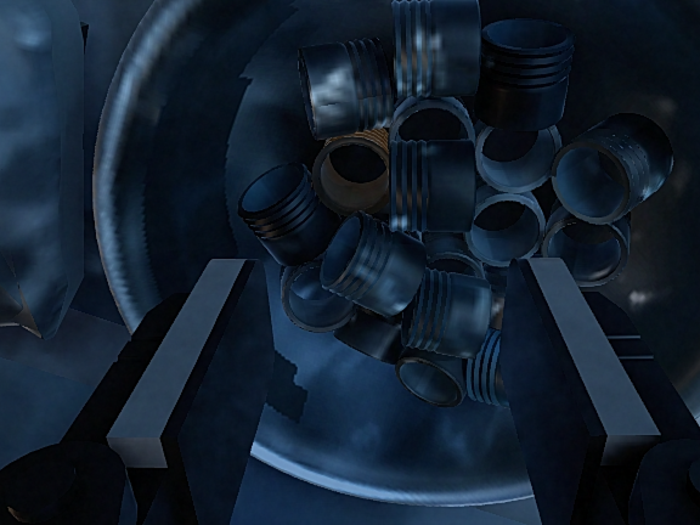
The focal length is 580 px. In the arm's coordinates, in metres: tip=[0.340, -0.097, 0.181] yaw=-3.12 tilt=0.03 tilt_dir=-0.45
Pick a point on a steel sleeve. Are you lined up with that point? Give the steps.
Steel sleeve: pixel (424, 193)
Spot straight below the gripper: (397, 125)
Error right in the image ≈ 0.009 m
Error up in the image ≈ -0.012 m
Image right, in the arm's axes = (cos(yaw), sin(yaw)) = (cos(-3.12), sin(-3.12)) = (-1.000, -0.022)
Image up, in the arm's axes = (-sin(yaw), cos(yaw)) = (0.022, -1.000)
Move = error right × image right + error up × image up = 0.009 × (-1.000, -0.022) + (-0.012) × (0.022, -1.000) = (-0.009, 0.012) m
Target = tip + move = (0.340, -0.097) + (-0.009, 0.012) = (0.331, -0.085) m
Length of the move = √((-0.009)² + 0.012²) = 0.015 m
Lined up (within 0.02 m)? 0.015 < 0.02, so yes
